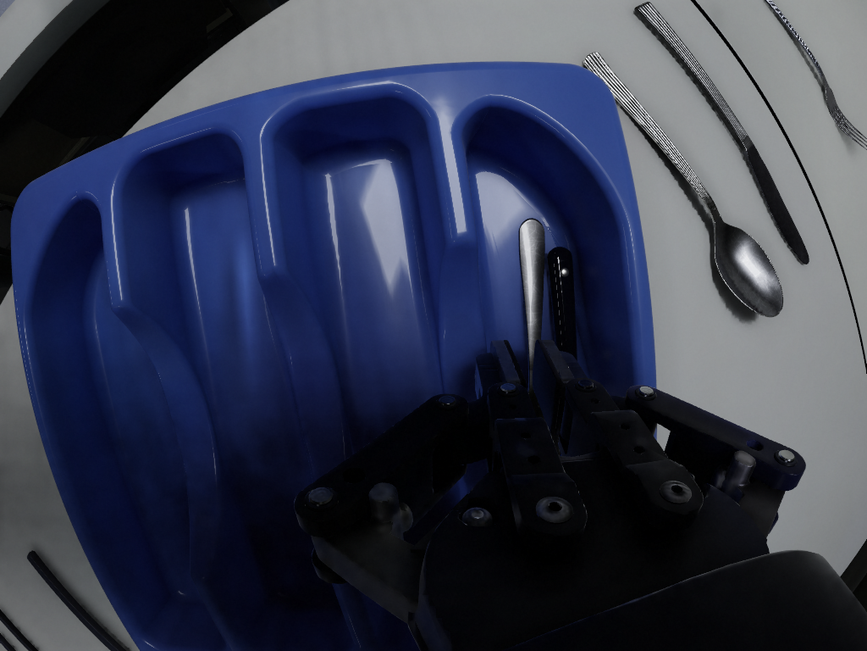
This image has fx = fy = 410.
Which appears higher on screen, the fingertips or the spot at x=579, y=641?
the fingertips
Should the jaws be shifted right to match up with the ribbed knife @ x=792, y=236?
yes
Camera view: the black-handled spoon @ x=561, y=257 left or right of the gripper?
right
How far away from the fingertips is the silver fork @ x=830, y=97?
~37.9 cm
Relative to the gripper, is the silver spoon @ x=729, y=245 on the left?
no
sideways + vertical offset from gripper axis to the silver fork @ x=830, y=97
right by 31.0 cm, then up by 18.9 cm
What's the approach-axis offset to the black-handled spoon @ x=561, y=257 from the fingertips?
~2.9 cm
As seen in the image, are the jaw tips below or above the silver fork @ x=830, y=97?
below
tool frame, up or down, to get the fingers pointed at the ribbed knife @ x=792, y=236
up
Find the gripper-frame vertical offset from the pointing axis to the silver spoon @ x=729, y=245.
up by 4.8 cm
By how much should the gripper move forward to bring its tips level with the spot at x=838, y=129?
~10.7 cm
